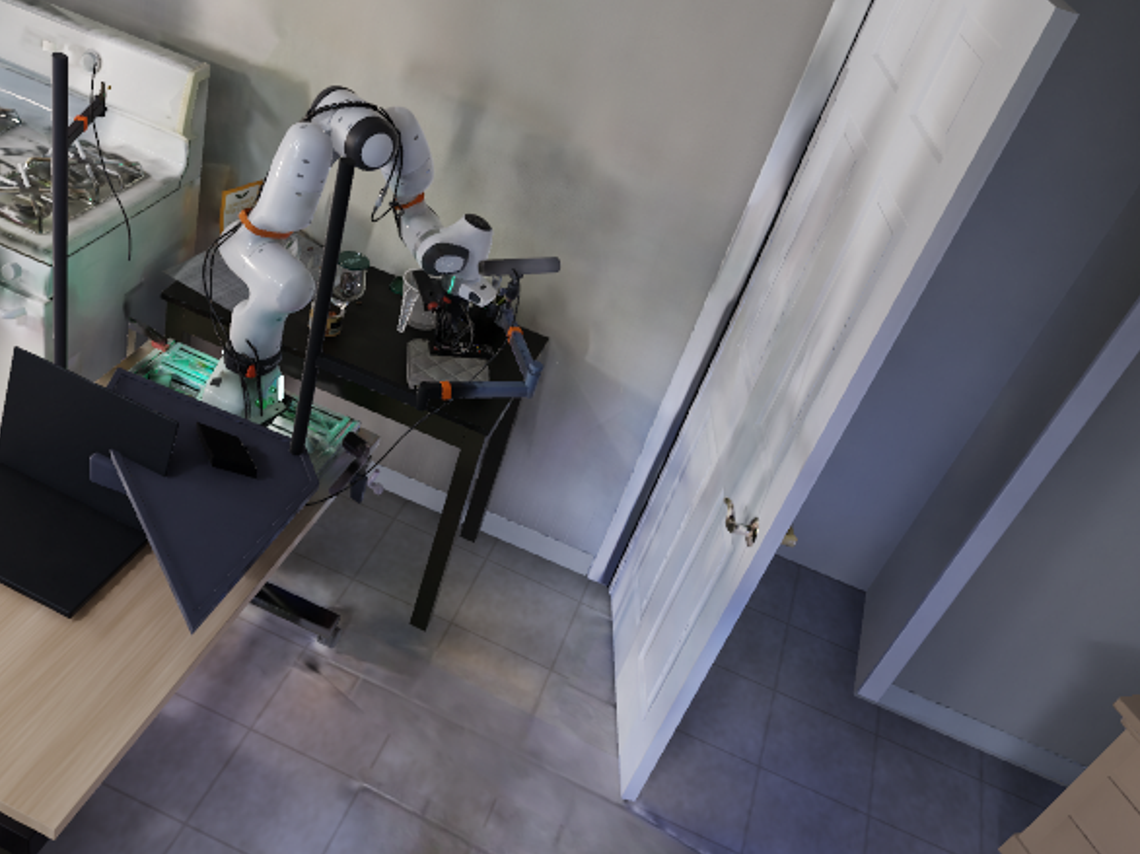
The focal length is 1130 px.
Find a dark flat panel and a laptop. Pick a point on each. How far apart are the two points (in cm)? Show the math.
Dark flat panel: pixel (220, 533), depth ~ 206.7 cm
Laptop: pixel (34, 502), depth ~ 220.2 cm
Offset in the image plane ~ 39.2 cm
Depth offset = 220.2 - 206.7 = 13.5 cm
Straight-line distance = sqrt(offset in the image plane**2 + depth offset**2) = sqrt(39.2**2 + 13.5**2) = 41.5 cm
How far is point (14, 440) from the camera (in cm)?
223.4
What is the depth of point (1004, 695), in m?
3.21
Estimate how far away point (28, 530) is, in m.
2.15
